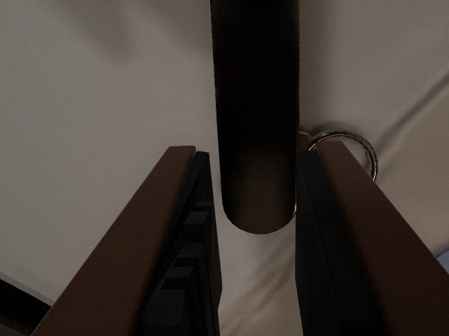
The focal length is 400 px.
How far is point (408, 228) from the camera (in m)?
0.040
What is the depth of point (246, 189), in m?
0.065
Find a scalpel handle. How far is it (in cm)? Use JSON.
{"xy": [255, 124], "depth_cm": 6.0}
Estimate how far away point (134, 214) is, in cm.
4.4
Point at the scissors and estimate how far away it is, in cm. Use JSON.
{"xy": [303, 138], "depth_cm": 11.3}
